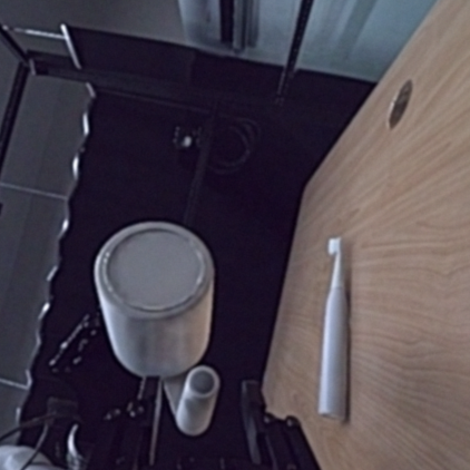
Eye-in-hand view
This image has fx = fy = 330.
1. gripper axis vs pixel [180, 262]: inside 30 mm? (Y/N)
N.
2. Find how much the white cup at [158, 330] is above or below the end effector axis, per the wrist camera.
Up: 30 mm.
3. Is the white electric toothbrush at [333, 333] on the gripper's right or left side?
Right.
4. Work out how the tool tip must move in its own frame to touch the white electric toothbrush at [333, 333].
Right: 149 mm, down: 66 mm, forward: 171 mm.
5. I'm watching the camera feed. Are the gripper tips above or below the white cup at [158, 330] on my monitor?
Below.
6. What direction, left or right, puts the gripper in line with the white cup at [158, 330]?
Left.
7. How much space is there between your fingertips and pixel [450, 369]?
Approximately 150 mm.
